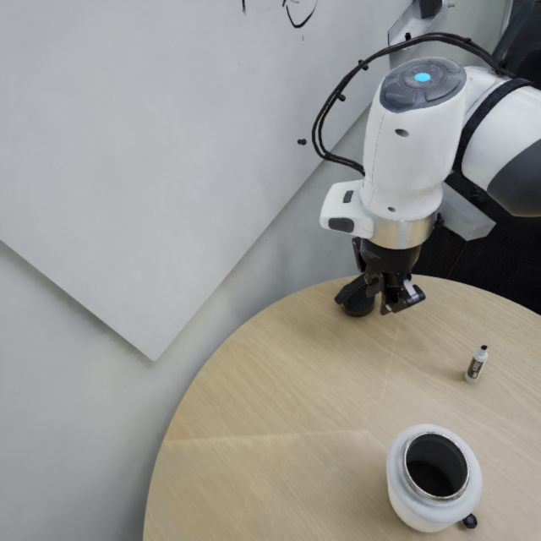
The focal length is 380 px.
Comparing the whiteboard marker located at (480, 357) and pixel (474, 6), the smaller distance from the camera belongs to the whiteboard marker located at (480, 357).
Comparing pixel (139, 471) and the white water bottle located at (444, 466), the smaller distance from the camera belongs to the white water bottle located at (444, 466).
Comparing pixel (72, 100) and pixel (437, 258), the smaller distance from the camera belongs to pixel (72, 100).
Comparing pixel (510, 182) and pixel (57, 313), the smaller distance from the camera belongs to pixel (510, 182).
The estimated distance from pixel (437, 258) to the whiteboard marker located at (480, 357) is 1.075 m.
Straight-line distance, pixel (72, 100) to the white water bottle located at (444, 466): 0.624 m.
